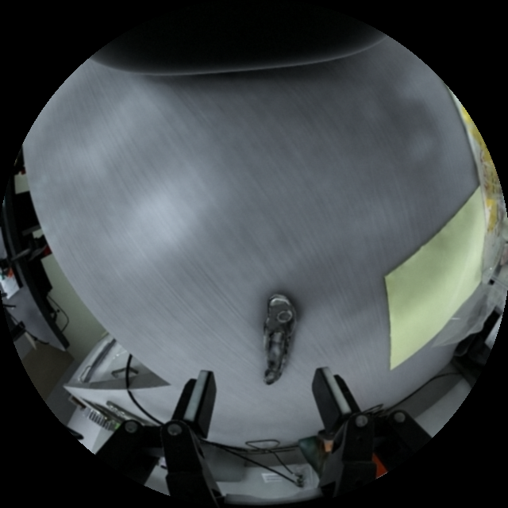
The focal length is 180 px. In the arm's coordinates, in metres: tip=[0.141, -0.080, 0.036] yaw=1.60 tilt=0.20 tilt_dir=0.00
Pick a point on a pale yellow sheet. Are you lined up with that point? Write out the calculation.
Pale yellow sheet: pixel (445, 261)
Where the gripper would land: (262, 323)
Error right in the picture ≈ 0.210 m
Error up in the picture ≈ 0.051 m
Picture right, in the arm's axes = (cos(yaw), sin(yaw)) = (cos(1.60), sin(1.60)) = (-0.029, 1.000)
Picture up, in the arm's axes = (-sin(yaw), cos(yaw)) = (-1.000, -0.029)
Move = error right × picture right + error up × picture up = 0.210 × (-0.029, 1.000) + 0.051 × (-1.000, -0.029) = (-0.057, 0.209) m
Target = tip + move = (0.141, -0.080) + (-0.057, 0.209) = (0.084, 0.129) m
Length of the move = √((-0.057)² + 0.209²) = 0.217 m
Lined up (within 0.02 m)? 0.217 ≥ 0.02, so no
